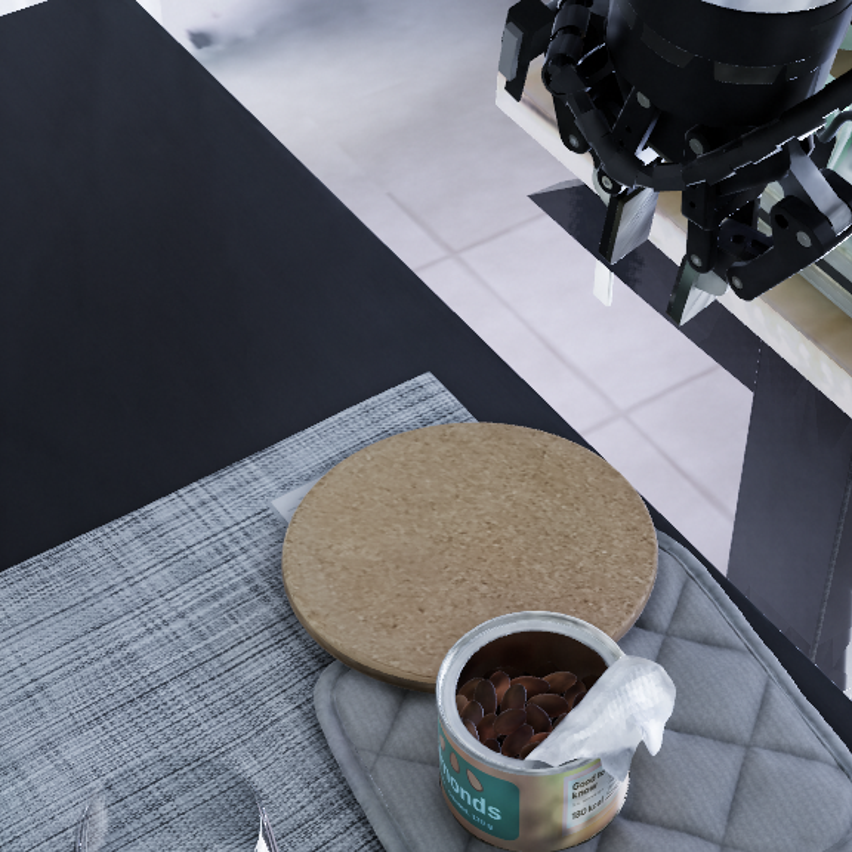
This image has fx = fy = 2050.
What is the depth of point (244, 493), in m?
1.045
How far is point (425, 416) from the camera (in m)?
1.090
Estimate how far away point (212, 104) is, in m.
1.281
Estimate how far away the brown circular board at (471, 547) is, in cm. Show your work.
Physical size: about 18.4 cm
Opposite edges: (288, 598), (643, 500)
Apparent size = sqrt((643 - 288)^2 + (598 - 500)^2) = 368 px
Distance from the camera = focal length * physical size / apparent size = 2050 * 18.4 / 368 = 102.5 cm
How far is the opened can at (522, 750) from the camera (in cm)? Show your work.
Physical size: about 10.5 cm
Opposite edges: (471, 836), (597, 627)
Apparent size = sqrt((597 - 471)^2 + (836 - 627)^2) = 244 px
Distance from the camera = focal length * physical size / apparent size = 2050 * 10.5 / 244 = 88.2 cm
